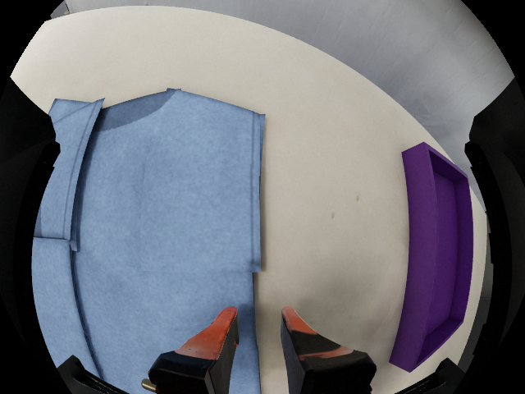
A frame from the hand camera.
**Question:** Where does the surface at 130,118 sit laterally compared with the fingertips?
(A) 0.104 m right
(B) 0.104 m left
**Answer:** B

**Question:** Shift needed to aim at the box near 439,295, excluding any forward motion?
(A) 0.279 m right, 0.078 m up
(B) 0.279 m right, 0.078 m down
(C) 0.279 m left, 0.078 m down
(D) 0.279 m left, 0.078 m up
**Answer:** B

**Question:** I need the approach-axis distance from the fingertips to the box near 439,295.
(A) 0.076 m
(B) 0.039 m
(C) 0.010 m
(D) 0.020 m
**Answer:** A

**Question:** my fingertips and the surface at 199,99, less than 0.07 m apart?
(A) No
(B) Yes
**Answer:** A

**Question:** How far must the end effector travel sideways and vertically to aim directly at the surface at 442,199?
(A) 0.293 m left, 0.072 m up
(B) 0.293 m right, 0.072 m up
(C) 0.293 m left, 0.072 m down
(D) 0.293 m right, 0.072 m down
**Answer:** B

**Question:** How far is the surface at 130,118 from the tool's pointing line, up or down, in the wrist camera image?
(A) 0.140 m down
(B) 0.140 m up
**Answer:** B

